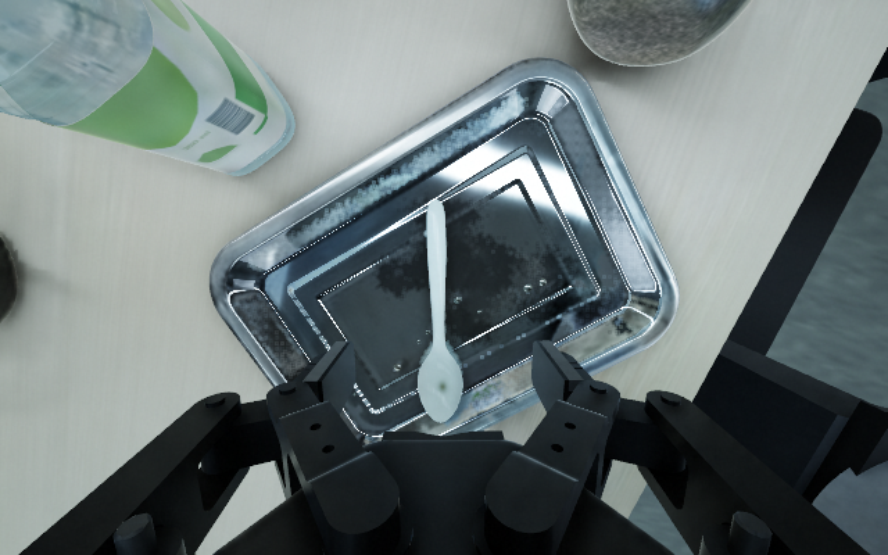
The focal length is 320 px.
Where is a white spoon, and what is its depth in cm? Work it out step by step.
Pixel: (448, 385)
Edges: (440, 202), (440, 423)
Apparent size = 423 − 202 = 221 px
Real size ≈ 14.9 cm
Depth = focal length × real size / apparent size = 320 × 14.9 / 221 = 21.6 cm
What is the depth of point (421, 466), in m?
0.070
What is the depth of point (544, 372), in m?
0.127
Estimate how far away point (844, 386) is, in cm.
99.5
